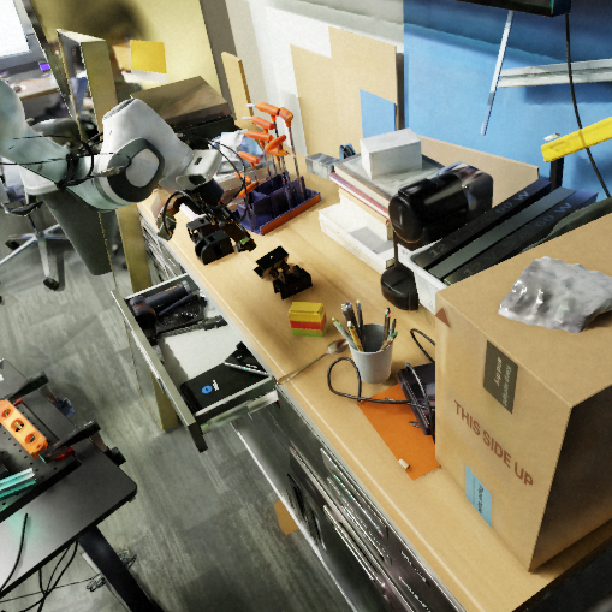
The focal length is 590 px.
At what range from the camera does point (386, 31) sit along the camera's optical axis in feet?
5.90

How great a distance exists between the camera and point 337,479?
3.378ft

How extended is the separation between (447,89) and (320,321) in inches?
34.23

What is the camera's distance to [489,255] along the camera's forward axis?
99.3 centimetres

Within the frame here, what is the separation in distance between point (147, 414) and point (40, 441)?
4.099 feet

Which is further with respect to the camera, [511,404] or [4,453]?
[4,453]

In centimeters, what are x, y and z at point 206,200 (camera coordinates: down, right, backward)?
(-19.7, -18.7, -114.7)

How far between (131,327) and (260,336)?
0.39 metres

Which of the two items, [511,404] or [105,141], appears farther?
[105,141]

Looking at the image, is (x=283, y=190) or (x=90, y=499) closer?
(x=90, y=499)

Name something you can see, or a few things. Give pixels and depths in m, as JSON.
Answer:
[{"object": "glossy black appliance", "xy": [415, 227], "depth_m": 1.064}, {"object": "white plastic bin", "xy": [423, 277], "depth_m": 1.008}]

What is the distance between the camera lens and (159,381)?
49.70 inches

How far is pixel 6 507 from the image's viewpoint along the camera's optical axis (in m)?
1.07

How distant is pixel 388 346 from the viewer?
3.158 feet

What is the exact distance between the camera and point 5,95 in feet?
2.95

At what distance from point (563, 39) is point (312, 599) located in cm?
156.4

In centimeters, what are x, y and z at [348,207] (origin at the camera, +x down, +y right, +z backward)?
(-22.8, 10.1, -139.6)

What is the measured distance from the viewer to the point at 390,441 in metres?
0.91
